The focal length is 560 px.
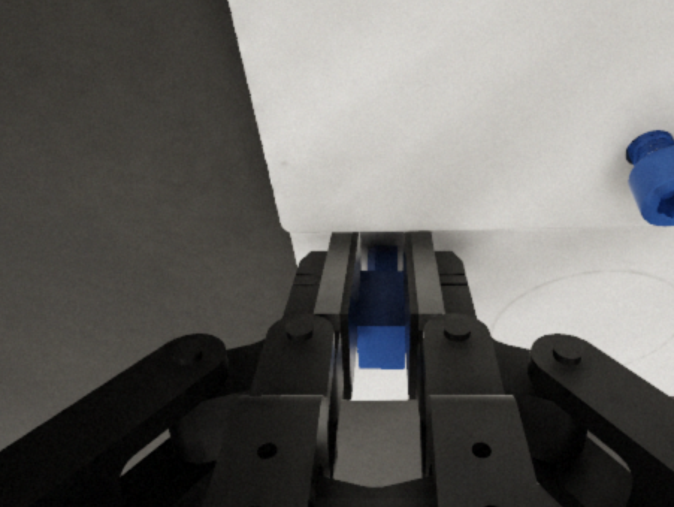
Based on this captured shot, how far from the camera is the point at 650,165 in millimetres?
94

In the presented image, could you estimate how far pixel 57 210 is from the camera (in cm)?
15.7

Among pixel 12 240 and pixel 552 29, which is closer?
pixel 552 29

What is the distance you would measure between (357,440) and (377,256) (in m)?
0.149

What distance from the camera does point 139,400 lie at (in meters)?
0.090

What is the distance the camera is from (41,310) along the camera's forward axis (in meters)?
0.195

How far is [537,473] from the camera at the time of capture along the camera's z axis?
0.324 ft

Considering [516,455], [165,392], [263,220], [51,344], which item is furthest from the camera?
[51,344]

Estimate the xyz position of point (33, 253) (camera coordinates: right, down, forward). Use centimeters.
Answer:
(-8.8, 0.0, 17.2)

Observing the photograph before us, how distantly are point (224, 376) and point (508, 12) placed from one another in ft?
0.248

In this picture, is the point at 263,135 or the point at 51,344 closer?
the point at 263,135

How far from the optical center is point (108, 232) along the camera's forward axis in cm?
16.3

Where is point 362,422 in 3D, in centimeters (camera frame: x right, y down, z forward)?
(1.2, 7.5, 25.3)

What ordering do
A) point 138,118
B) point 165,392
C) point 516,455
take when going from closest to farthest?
point 516,455 < point 165,392 < point 138,118

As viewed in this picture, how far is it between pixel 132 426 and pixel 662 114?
103 mm

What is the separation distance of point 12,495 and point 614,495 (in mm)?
88

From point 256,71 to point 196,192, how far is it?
0.194ft

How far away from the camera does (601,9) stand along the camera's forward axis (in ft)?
0.273

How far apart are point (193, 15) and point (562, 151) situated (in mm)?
77

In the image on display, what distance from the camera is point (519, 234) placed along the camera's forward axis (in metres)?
0.144

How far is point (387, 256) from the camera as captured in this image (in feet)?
0.485

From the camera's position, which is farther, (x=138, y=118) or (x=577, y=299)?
(x=577, y=299)

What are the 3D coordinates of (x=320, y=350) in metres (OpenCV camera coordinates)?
(-0.003, 0.016, 0.097)
